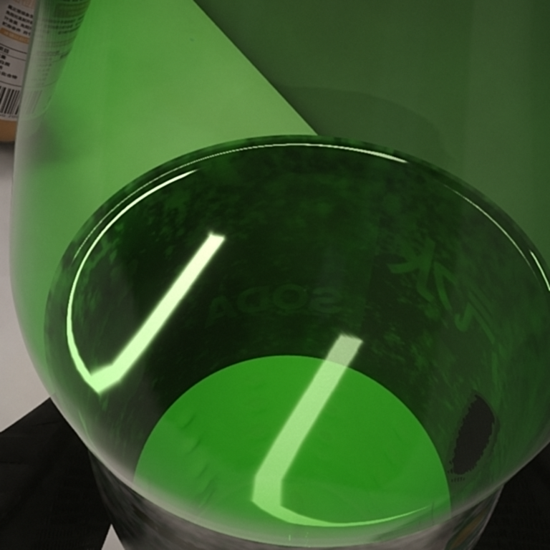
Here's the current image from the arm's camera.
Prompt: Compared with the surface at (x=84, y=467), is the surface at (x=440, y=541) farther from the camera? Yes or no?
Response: no

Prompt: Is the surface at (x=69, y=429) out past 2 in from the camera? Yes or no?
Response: yes

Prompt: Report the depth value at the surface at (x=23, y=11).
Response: 10.0 in

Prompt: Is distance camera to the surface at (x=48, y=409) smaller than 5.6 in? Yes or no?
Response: yes

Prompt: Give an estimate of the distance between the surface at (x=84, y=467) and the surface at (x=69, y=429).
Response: 0.4 in

